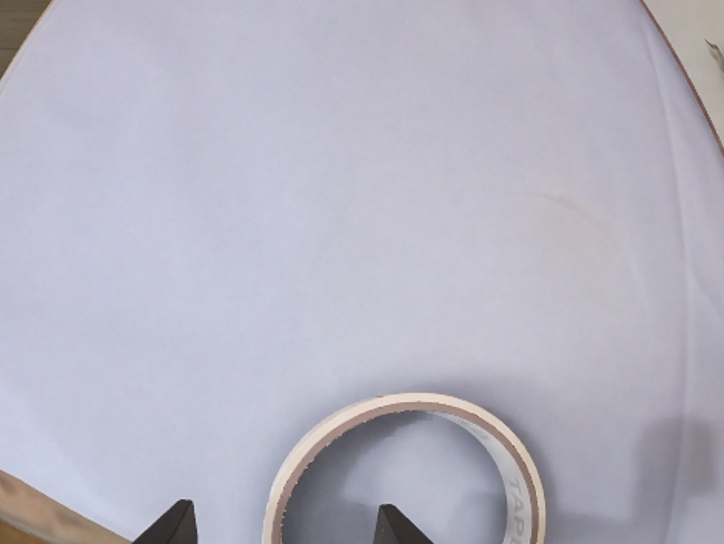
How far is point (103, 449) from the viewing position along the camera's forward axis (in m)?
0.128

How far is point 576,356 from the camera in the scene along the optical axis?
15.9cm

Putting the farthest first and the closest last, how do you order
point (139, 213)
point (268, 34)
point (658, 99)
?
point (658, 99), point (268, 34), point (139, 213)

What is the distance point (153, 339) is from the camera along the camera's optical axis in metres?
0.140

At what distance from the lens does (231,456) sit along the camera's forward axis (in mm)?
134

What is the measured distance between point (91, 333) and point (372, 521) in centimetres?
10.5

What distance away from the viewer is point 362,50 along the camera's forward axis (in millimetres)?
180

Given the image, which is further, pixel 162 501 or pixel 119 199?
pixel 119 199

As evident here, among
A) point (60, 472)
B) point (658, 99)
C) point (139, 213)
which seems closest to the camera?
point (60, 472)

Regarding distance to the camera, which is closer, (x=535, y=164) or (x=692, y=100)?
(x=535, y=164)

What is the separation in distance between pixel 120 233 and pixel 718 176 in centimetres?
26.1

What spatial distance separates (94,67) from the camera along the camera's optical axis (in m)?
0.162

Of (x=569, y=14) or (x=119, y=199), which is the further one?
(x=569, y=14)

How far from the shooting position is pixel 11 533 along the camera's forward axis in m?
0.765

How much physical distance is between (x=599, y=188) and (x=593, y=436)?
0.094 metres

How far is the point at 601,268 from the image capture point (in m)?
0.170

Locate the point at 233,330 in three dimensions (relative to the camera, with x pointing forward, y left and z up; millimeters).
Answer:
(144, 39, -18)

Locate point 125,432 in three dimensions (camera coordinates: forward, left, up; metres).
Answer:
(0.131, 0.071, -0.048)

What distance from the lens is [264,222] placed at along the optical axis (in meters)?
0.155

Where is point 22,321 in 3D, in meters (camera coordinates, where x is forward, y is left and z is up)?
(0.134, 0.111, -0.015)

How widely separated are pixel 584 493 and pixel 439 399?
0.072 meters

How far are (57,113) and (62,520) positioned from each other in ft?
0.477

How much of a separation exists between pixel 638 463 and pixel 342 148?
156 millimetres
